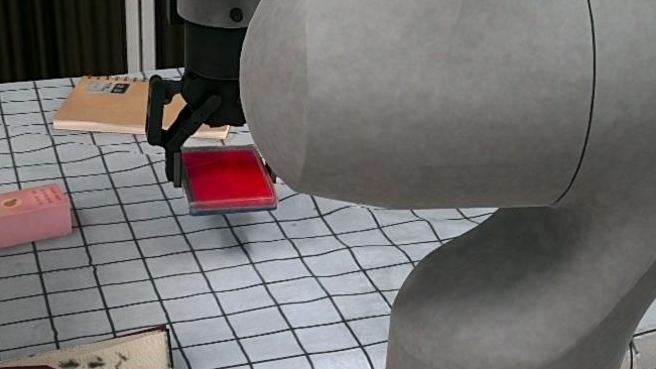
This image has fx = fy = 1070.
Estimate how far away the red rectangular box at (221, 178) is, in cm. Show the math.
Actual span: about 8.4 cm
Endpoints: (181, 182), (269, 175)
Span in the image = sqrt((269 - 181)^2 + (182 - 175)^2) = 88 px
Depth = focal length * actual span / span in the image = 1070 * 8.4 / 88 = 102.1 cm
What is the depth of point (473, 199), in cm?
43.5
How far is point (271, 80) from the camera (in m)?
0.41
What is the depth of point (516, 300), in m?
0.47
